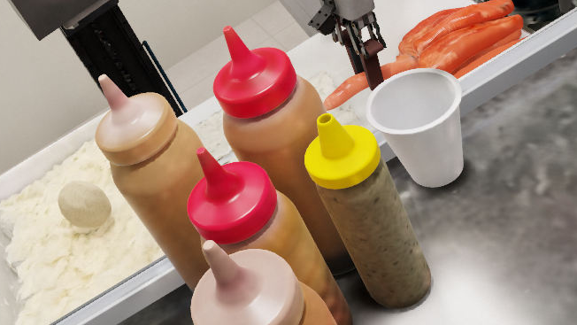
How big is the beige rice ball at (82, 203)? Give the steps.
Real size ≈ 8.1 cm
Opposite edges: (64, 185), (103, 224)
Apparent size = sqrt((103 - 64)^2 + (224 - 185)^2) = 55 px
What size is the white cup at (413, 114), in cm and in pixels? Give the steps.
Real size ≈ 9.0 cm
Opposite edges: (412, 69), (415, 181)
Apparent size = sqrt((415 - 412)^2 + (181 - 69)^2) = 112 px
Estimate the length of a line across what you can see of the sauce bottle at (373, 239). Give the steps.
Real size ≈ 4.6 cm
Opposite edges: (347, 250), (411, 224)
Apparent size = sqrt((411 - 347)^2 + (250 - 224)^2) = 69 px
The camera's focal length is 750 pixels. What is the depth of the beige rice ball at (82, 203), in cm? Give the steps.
Depth = focal length * real size / apparent size = 750 * 8.1 / 55 = 110.5 cm
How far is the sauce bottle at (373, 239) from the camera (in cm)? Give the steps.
Depth = focal length * real size / apparent size = 750 * 4.6 / 69 = 50.0 cm
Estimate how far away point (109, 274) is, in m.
1.042
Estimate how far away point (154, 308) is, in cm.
63.8
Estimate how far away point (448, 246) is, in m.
0.555
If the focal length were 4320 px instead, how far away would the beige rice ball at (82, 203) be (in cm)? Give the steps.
Depth = focal length * real size / apparent size = 4320 * 8.1 / 55 = 636.2 cm
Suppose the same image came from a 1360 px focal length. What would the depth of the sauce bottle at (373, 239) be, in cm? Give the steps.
Depth = focal length * real size / apparent size = 1360 * 4.6 / 69 = 90.7 cm
